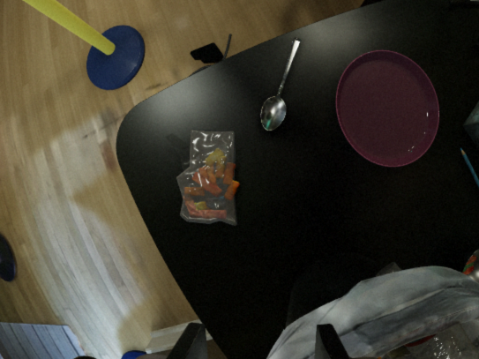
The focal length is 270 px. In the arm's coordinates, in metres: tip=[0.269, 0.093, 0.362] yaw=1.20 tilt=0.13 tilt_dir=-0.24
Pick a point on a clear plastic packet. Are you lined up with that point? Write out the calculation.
Clear plastic packet: at (200, 183)
Spot straight below the gripper: (261, 210)
Offset right in the image ~ -0.088 m
Offset up in the image ~ 0.044 m
Image right, in the arm's axes = (cos(yaw), sin(yaw)) = (cos(1.20), sin(1.20)) = (0.362, 0.932)
Image up, in the arm's axes = (-sin(yaw), cos(yaw)) = (-0.932, 0.362)
Move = offset right * image right + offset up * image up = -0.088 * (0.362, 0.932) + 0.044 * (-0.932, 0.362) = (-0.073, -0.066) m
New position = tip + move = (0.269, 0.093) + (-0.073, -0.066) = (0.196, 0.027) m
Length of the move = sqrt((-0.073)**2 + (-0.066)**2) = 0.098 m
Lined up (within 0.02 m)? 0.098 >= 0.02, so no
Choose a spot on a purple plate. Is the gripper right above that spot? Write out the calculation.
Purple plate: at (377, 114)
Spot straight below the gripper: (261, 210)
Offset right in the image ~ 0.184 m
Offset up in the image ~ 0.149 m
Image right, in the arm's axes = (cos(yaw), sin(yaw)) = (cos(1.20), sin(1.20)) = (0.362, 0.932)
Image up, in the arm's axes = (-sin(yaw), cos(yaw)) = (-0.932, 0.362)
Move = offset right * image right + offset up * image up = 0.184 * (0.362, 0.932) + 0.149 * (-0.932, 0.362) = (-0.072, 0.225) m
New position = tip + move = (0.269, 0.093) + (-0.072, 0.225) = (0.197, 0.318) m
Length of the move = sqrt((-0.072)**2 + 0.225**2) = 0.236 m
Lined up (within 0.02 m)? 0.236 >= 0.02, so no
